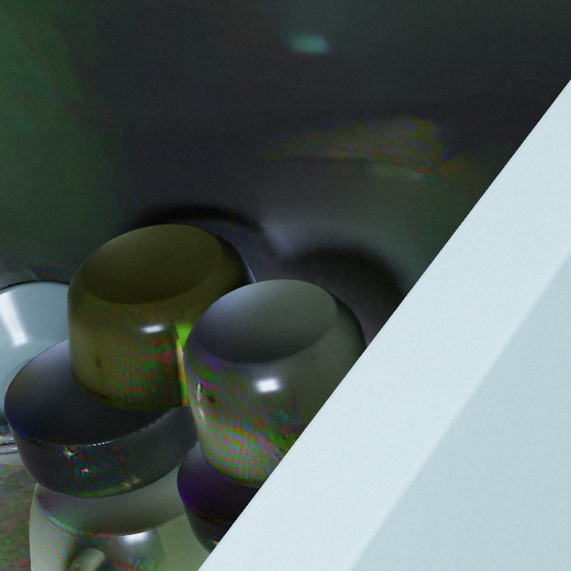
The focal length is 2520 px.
(1) closer one? point (561, 406) / the stacked bowls at (9, 451)
Solution: point (561, 406)
(2) In terms of distance to the camera, which is greater: point (252, 507) or point (153, 117)?
Solution: point (153, 117)
(3) Which of point (347, 17) and point (499, 223) is at the front, depth-wise?
Solution: point (499, 223)
